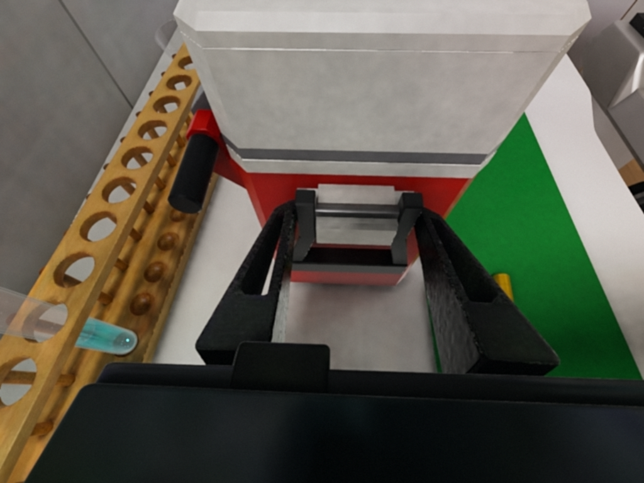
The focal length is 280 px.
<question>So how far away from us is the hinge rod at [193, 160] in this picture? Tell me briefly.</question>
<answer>The depth is 0.106 m.</answer>
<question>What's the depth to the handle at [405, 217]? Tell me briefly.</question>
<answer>About 0.115 m.</answer>
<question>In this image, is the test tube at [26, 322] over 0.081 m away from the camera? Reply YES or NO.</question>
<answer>YES.</answer>
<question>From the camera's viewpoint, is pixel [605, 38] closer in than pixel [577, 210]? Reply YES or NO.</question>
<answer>NO.</answer>
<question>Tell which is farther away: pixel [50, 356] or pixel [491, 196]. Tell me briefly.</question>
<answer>Pixel [491, 196] is farther.</answer>
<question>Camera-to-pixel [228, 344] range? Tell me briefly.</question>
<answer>Roughly 0.064 m.</answer>
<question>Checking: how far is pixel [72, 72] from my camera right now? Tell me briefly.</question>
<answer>0.282 m or so.</answer>
